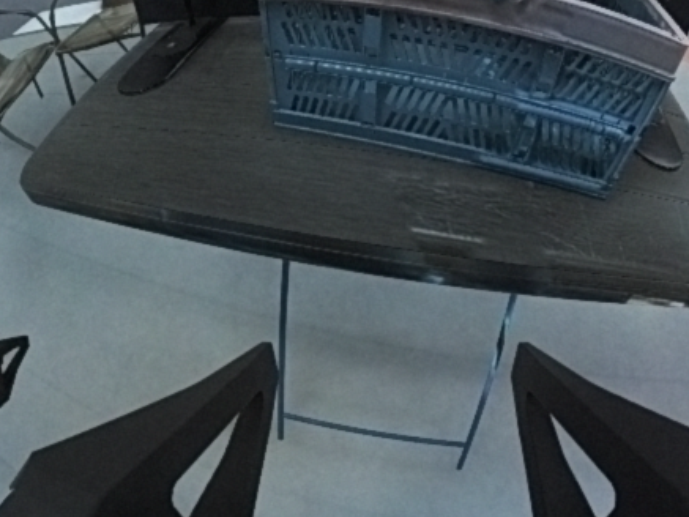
> What lateral offset do the fingertips have to make up to be aligned with the surface at (8, 388)? Give it in inches. Answer in a sentence.
Centering the tool tip on the surface at (8, 388) calls for a sideways translation of 15.2in to the left.
> What lateral offset do the fingertips have to make up to be aligned with the blue basket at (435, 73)? Give it in inches. Answer in a sentence.
To be in line with the blue basket, the fingertips should slide 1.1in to the right.
> how far left or right do the fingers have to go to be in line with the surface at (238, 55)
Give it in inches. Answer in a sentence.
The left/right gap between the gripper fingers and the surface at (238, 55) measures 7.1in to the left.
> Determine the axial distance between the fingertips and the blue basket. Give it in inches. Answer in a sentence.
For the fingertips to be even with the blue basket, the arm must advance 7.8in.
> Quick check: fingertips to the surface at (8, 388), along the approach axis, how far? Give it in inches. Answer in a sentence.
Measured along the approach axis, the fingertips are short of the surface at (8, 388) by 2.8in.
> For alignment with the blue basket, how much vertical motion in the tool frame does the gripper need? Give it in inches. Answer in a sentence.
The gripper's vertical error to the blue basket, expressed in its own frame, is 2.8in up.
> Say whether the arm needs to shift left or right to align with the surface at (538, 68). Answer in a sentence.
To bring the tool in line with the surface at (538, 68), nudge it right.
